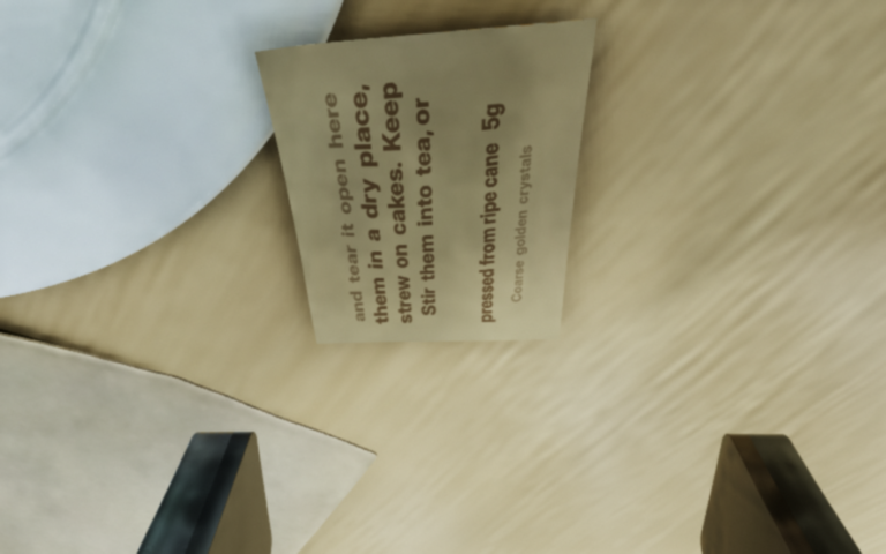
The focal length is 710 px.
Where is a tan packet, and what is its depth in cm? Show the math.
Position in the image: (483, 173)
Endpoints: (290, 204), (575, 178)
Size in the image = sqrt((575 - 290)**2 + (204 - 178)**2) = 286 px
Actual size ~ 4.5 cm
Depth = focal length * actual size / size in the image = 710 * 4.5 / 286 = 11.2 cm
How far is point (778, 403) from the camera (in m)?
0.151
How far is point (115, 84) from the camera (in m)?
0.098
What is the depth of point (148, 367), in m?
0.143
